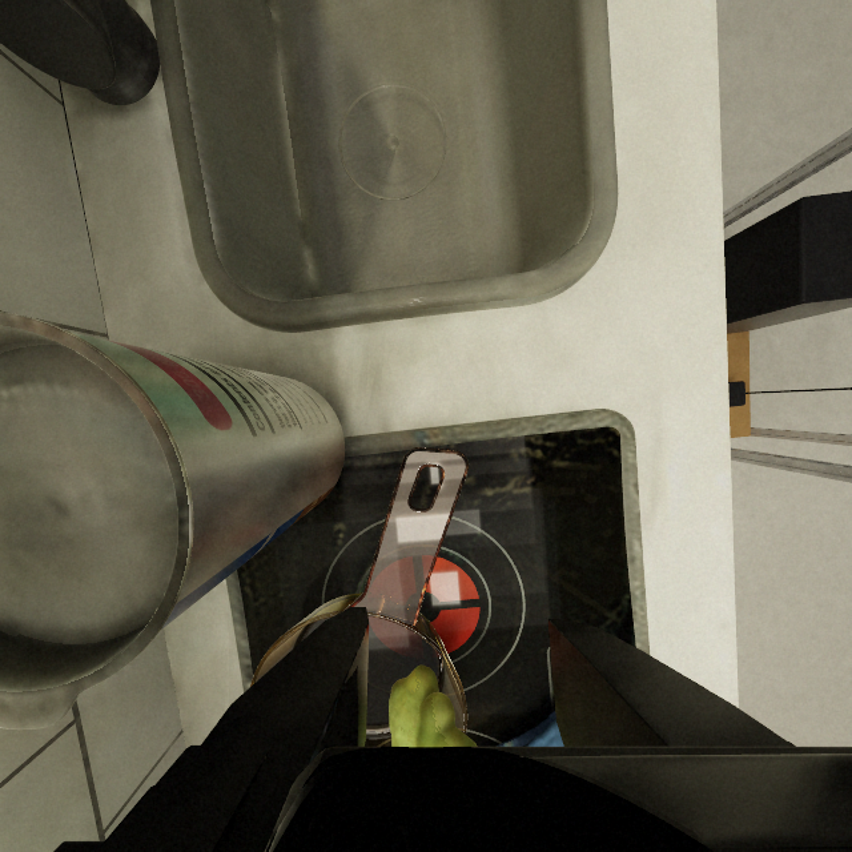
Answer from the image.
To aim the arm at the surface at 668,238, jog it 0.096m right and 0.143m up.
Measured sideways from the fingers, the position of the surface at 461,521 is 0.008m right.
From the end effector fingertips to the surface at 280,23 it is 0.330m.
The approach depth from the fingertips to the surface at 668,238 is about 0.030m.
In the gripper's forward direction, the gap from the tips to the surface at 461,521 measures 0.054m.
In the wrist view, the vertical jog that puts the tool tip in line with the surface at 461,521 is 0.022m up.
